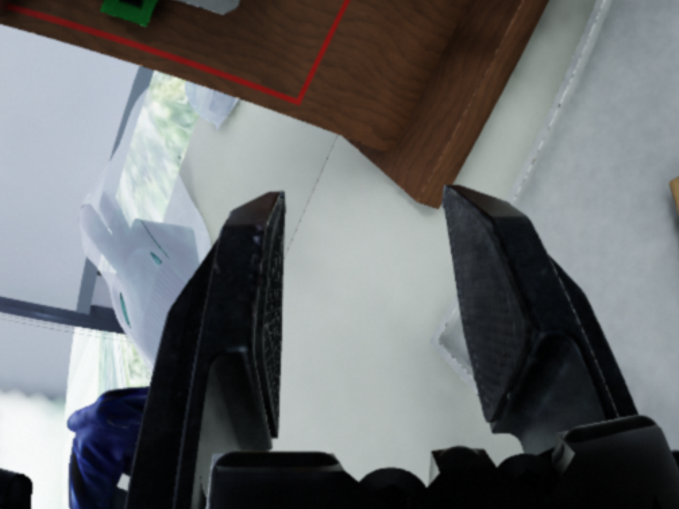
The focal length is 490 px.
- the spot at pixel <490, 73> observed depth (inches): 8.0
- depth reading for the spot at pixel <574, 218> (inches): 6.7
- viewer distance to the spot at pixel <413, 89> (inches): 9.2
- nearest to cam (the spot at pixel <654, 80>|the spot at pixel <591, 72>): spot at pixel <654, 80>
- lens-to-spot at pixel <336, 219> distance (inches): 12.3
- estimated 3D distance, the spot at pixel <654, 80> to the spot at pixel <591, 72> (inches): 1.1
